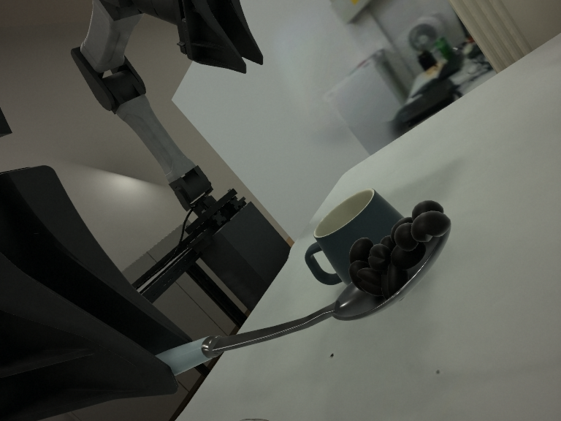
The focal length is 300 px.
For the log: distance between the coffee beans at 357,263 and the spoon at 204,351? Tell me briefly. Somewhere around 67 millimetres.
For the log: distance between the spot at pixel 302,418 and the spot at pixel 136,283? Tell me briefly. Somewhere around 1054 millimetres.
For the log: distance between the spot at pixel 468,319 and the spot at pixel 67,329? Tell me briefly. Somewhere around 239 millimetres.
